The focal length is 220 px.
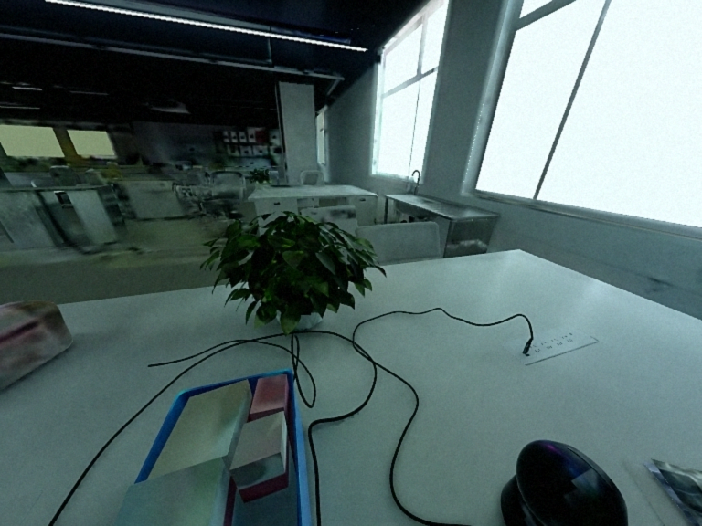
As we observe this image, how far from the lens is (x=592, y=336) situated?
0.634 metres

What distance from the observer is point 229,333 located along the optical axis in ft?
2.033

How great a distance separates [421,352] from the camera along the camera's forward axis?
57.0 centimetres

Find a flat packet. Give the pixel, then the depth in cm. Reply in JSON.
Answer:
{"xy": [672, 516], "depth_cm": 31.2}

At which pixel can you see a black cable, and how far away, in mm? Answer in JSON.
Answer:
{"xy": [427, 522], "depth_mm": 299}

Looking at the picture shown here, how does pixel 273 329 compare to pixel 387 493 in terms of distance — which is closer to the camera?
pixel 387 493

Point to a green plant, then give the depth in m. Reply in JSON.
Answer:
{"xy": [318, 275], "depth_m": 0.485}

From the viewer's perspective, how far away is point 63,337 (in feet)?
1.790

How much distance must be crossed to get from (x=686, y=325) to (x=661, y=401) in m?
0.453

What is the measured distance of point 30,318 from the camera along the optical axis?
0.490 m

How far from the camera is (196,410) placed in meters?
0.290

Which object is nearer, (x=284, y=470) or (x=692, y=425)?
(x=284, y=470)

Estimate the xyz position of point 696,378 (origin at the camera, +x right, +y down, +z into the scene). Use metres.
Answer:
(0.813, 0.273, 0.516)

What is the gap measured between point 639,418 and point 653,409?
0.174 feet

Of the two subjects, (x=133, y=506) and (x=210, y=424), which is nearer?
(x=133, y=506)

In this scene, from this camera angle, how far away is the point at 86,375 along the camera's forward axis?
496mm

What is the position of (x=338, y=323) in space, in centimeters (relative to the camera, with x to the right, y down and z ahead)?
(-3.7, 18.4, 66.4)

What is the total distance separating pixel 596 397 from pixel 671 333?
466 millimetres

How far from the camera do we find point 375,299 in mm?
777

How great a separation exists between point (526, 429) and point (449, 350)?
0.656ft
